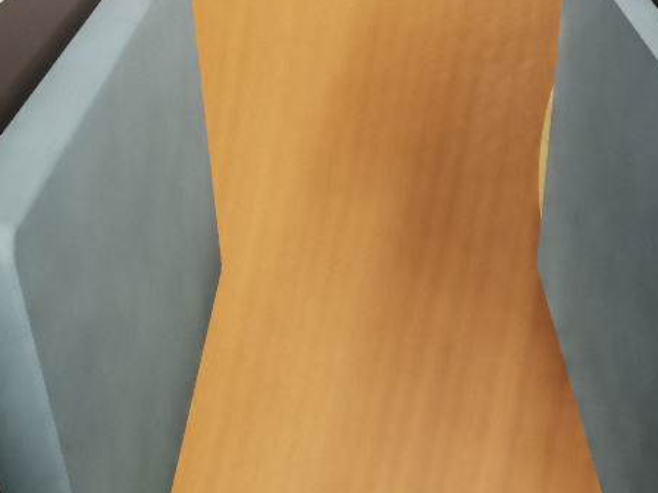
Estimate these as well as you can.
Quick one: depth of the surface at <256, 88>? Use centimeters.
16.9 centimeters from the camera.
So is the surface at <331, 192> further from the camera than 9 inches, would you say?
no
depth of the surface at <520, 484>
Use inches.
It's 7.1 inches away.
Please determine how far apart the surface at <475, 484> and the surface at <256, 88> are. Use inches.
Around 3.4 inches, point to point.
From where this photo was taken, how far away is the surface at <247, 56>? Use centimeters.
Close to 16.8 centimeters.
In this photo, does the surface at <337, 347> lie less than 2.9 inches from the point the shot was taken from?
no
